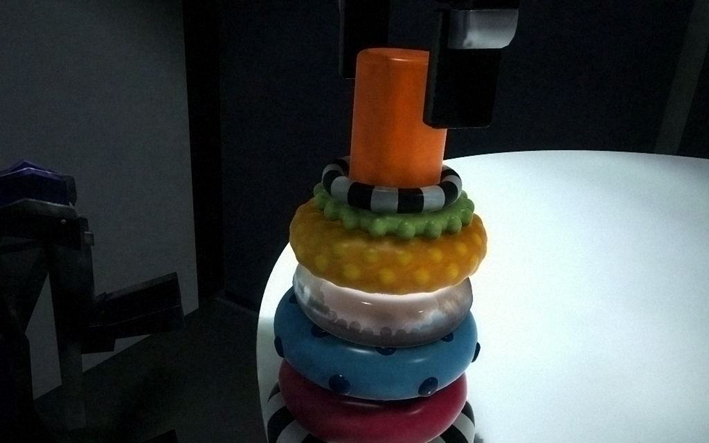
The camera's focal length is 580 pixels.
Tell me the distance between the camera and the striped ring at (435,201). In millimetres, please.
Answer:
224 mm
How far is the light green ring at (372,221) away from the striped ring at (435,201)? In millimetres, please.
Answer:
26 mm
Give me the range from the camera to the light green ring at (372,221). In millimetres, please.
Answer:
220 mm
